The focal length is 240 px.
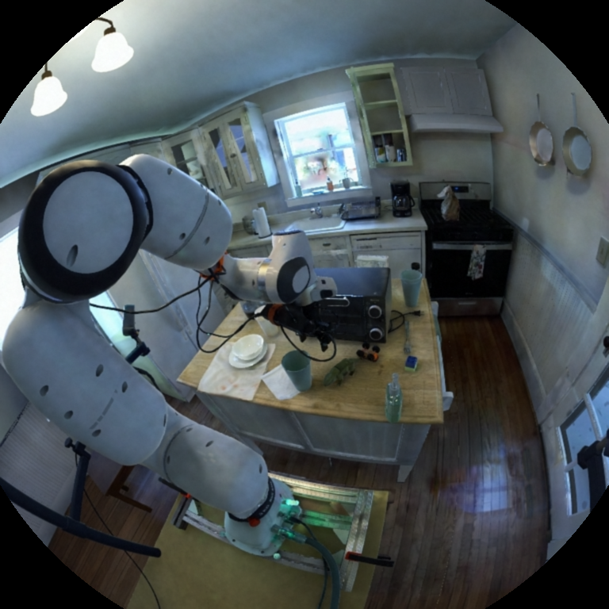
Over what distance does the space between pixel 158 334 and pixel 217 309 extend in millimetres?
741

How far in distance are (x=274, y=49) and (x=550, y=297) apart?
2.55m

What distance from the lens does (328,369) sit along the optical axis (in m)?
0.82

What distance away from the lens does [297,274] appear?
472mm

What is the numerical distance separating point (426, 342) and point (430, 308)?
214 millimetres

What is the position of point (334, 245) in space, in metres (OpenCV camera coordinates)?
(0.267, -0.530, 2.133)

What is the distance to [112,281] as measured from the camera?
13.1cm

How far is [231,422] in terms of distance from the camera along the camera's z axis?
1.11 metres

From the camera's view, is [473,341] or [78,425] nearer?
[78,425]

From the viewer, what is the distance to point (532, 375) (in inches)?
46.59

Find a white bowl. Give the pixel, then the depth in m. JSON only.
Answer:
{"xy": [244, 346], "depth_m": 1.002}

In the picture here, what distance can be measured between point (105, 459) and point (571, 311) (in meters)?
3.05

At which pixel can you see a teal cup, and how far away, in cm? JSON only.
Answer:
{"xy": [291, 361], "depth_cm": 75.8}

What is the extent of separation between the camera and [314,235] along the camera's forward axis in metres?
2.09

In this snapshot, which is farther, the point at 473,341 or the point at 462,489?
the point at 473,341

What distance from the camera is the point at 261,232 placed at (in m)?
2.34

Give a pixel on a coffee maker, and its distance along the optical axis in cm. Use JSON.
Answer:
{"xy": [398, 189], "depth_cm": 192.1}

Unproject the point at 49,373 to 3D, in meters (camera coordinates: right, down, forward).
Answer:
(-0.194, 0.052, 0.107)

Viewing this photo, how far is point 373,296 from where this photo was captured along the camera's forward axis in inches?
29.87

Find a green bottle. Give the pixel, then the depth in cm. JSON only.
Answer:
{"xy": [392, 402], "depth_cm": 54.4}

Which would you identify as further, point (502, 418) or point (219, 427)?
point (219, 427)
